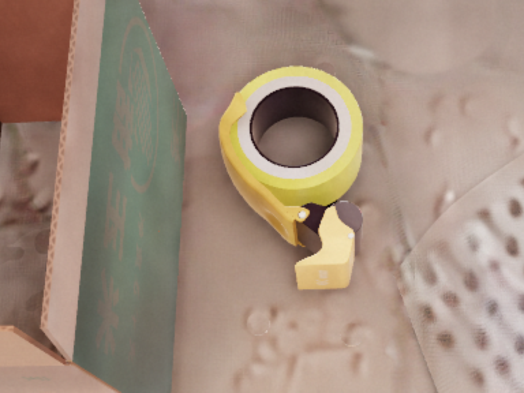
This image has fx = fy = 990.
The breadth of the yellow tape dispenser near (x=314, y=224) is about 10 centimeters.
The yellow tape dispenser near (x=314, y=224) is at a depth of 74 centimeters.
